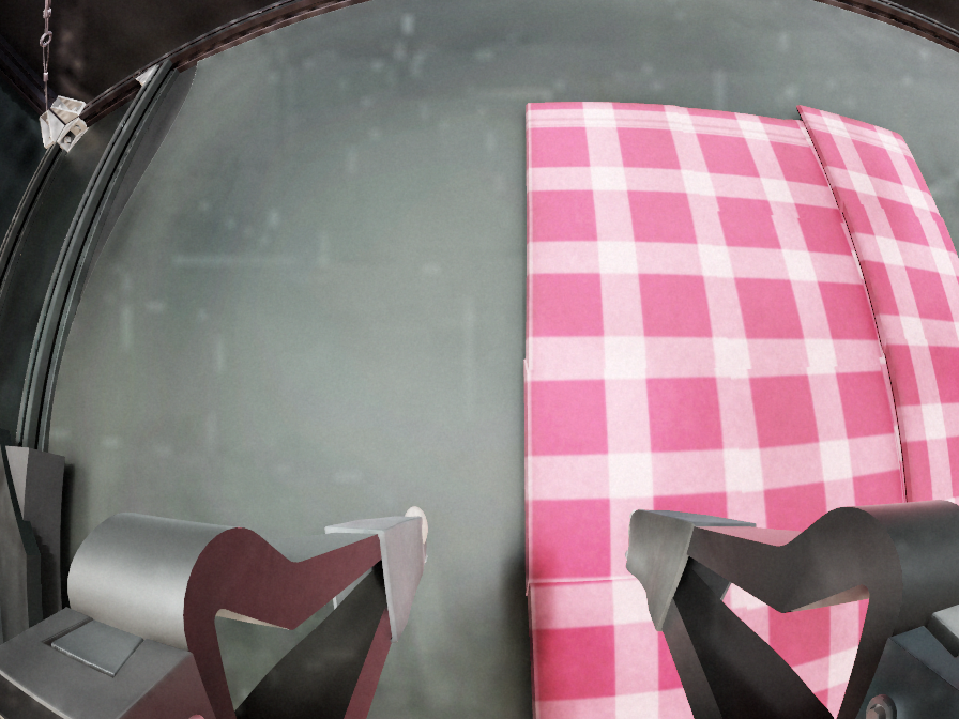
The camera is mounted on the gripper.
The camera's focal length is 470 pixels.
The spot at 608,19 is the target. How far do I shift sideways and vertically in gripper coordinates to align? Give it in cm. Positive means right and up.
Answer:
(5.7, 27.2)
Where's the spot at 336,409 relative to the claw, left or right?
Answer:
left
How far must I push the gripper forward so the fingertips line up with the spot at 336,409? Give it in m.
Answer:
0.061
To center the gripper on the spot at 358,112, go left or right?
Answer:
left
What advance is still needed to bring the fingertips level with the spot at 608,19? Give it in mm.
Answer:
116
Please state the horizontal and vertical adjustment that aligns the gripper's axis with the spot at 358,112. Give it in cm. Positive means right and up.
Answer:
(-8.8, 19.0)
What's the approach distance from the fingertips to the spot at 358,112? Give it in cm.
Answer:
10.6
